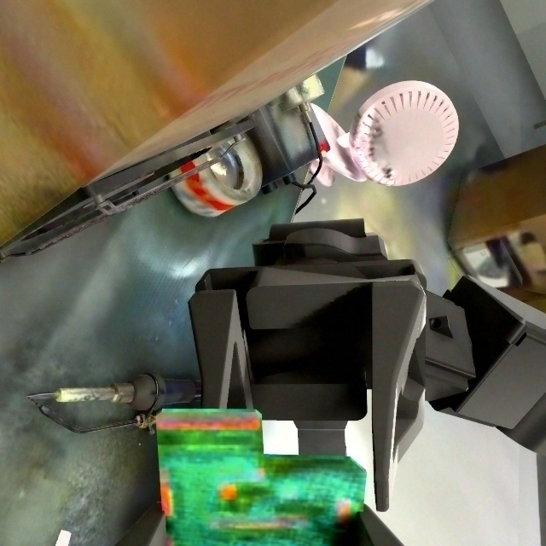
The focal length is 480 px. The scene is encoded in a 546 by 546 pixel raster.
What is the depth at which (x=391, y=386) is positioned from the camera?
153 millimetres

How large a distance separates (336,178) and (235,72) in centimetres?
188.2

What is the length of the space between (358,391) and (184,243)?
0.879 feet

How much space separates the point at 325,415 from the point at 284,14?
16.3 cm

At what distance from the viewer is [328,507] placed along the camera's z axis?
0.308ft

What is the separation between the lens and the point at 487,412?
40.0cm

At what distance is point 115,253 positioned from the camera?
0.384m

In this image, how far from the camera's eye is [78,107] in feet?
0.596

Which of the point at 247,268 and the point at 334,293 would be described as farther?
the point at 247,268

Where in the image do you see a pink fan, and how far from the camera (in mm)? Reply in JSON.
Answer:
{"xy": [421, 139], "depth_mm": 568}

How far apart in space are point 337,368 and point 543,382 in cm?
26.9

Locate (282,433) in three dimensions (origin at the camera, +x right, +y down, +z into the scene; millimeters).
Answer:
(29, 474, 1417)

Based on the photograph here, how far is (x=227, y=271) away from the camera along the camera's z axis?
222 millimetres

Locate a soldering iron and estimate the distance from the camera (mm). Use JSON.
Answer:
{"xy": [163, 391], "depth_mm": 356}

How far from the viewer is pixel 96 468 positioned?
13.17 inches

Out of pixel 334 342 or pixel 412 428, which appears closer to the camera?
pixel 412 428

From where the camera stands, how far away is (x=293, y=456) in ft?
0.297

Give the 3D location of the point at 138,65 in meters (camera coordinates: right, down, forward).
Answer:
(-0.044, -0.068, 0.158)
